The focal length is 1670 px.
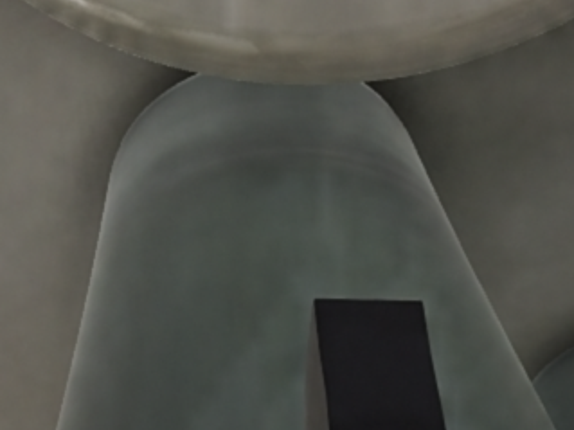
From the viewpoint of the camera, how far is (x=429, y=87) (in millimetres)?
299

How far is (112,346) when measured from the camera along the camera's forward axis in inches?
9.20

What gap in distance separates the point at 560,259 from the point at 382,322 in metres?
0.230

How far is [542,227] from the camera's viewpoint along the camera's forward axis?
0.320 m

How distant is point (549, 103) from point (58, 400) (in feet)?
0.378

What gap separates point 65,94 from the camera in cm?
29.3

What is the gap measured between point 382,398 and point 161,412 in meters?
0.119

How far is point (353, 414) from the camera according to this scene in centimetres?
9.3

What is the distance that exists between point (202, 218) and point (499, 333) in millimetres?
47

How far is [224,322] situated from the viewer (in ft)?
0.728

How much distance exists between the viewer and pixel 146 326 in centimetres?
23.0

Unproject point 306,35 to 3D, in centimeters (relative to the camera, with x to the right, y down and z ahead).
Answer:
(0.3, -2.7, 24.8)

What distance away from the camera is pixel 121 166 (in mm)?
286

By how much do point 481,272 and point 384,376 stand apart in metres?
0.232

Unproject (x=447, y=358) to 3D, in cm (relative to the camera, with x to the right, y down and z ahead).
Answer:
(2.1, 1.9, 21.9)

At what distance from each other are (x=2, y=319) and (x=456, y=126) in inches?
3.75

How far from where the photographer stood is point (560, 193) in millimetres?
315

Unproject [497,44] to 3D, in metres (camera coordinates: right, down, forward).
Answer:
(0.031, -0.025, 0.247)
